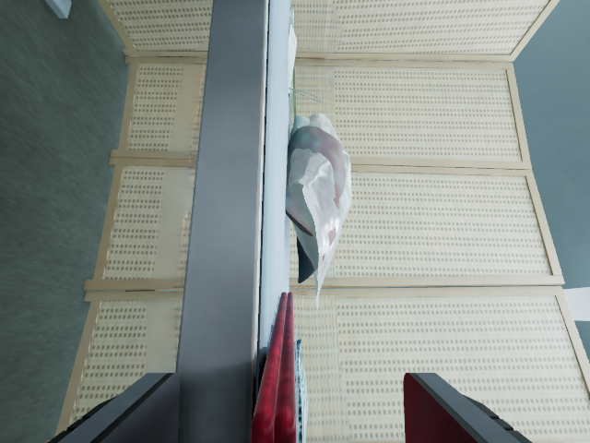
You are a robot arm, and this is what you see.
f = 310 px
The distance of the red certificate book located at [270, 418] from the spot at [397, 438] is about 44 inches.
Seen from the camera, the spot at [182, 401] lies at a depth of 3 inches.
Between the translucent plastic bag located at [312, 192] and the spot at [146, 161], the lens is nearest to the translucent plastic bag located at [312, 192].
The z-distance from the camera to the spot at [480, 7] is 46 inches.
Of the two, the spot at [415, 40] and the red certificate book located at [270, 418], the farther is the spot at [415, 40].
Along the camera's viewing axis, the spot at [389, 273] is 44 inches out.
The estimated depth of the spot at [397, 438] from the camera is 37 inches.
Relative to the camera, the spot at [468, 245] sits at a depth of 46 inches.
